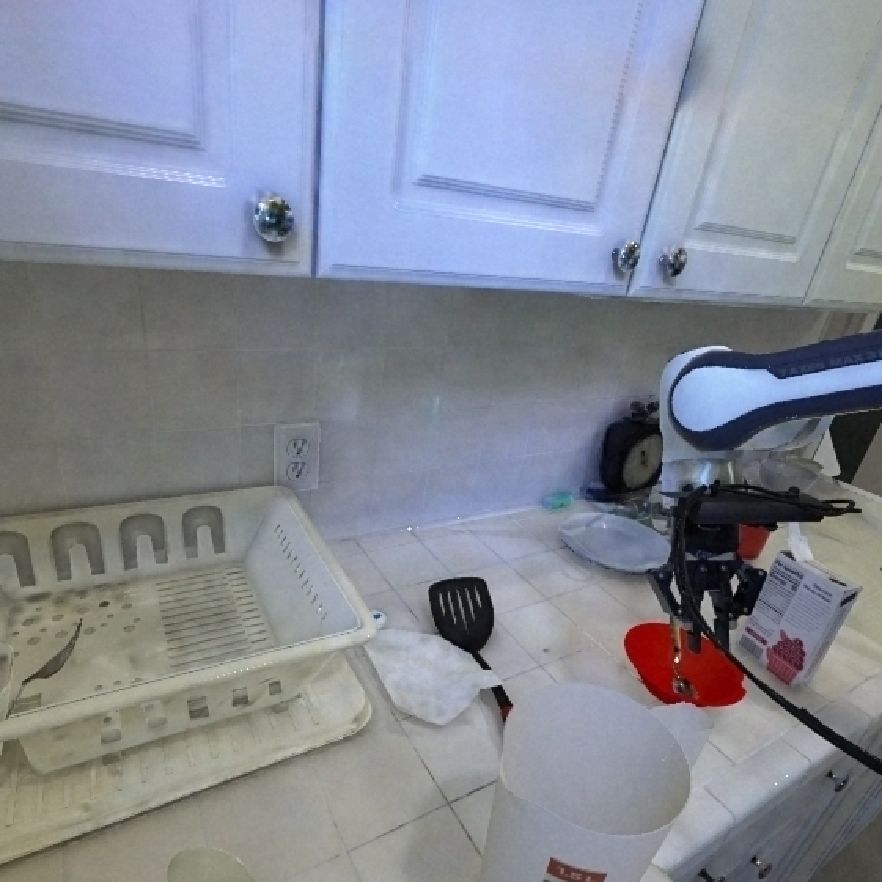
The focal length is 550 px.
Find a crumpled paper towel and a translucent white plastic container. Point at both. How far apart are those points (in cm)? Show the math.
Crumpled paper towel: at (411, 659), depth ≈ 72.1 cm
Translucent white plastic container: at (624, 774), depth ≈ 46.2 cm
Difference in the image plane ≈ 18.0 cm
Depth difference = 72.1 - 46.2 = 25.9 cm
Total distance = sqrt(difference in the image plane^2 + depth difference^2) = sqrt(18.0^2 + 25.9^2) = 31.5 cm
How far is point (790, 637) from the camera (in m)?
0.768
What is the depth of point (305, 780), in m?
0.569
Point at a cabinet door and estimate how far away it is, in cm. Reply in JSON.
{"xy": [764, 41], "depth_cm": 58.0}
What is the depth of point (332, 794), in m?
0.559
